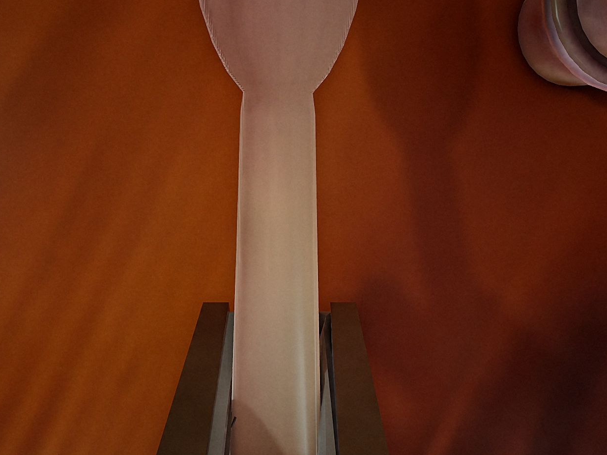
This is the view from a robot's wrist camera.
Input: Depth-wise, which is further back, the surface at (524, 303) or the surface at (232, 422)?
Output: the surface at (524, 303)
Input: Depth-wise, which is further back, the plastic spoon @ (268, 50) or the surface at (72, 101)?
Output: the surface at (72, 101)
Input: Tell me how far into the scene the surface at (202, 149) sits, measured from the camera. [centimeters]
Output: 13.4 centimetres
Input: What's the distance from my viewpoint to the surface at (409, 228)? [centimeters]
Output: 14.2 centimetres
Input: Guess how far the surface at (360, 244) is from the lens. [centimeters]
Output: 14.1 centimetres
